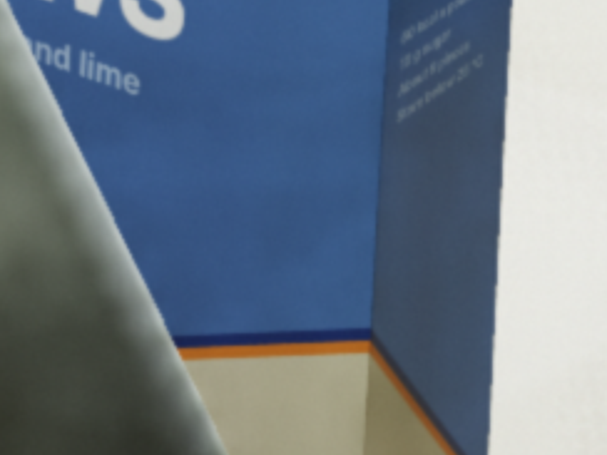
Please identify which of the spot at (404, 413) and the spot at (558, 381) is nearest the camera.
the spot at (404, 413)
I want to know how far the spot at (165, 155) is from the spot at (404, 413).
7.6 cm
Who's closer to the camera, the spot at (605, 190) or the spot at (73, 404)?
the spot at (73, 404)
